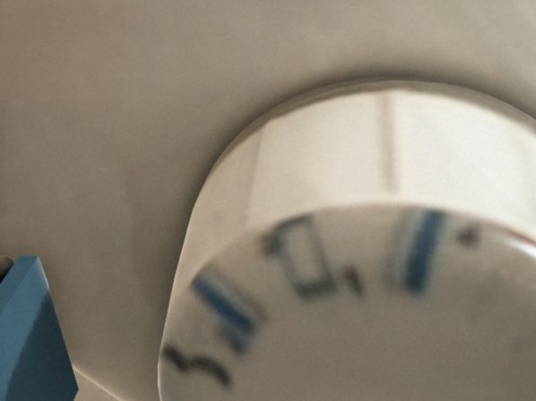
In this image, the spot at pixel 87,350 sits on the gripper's left.
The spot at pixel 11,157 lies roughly 5 centimetres from the fingertips.
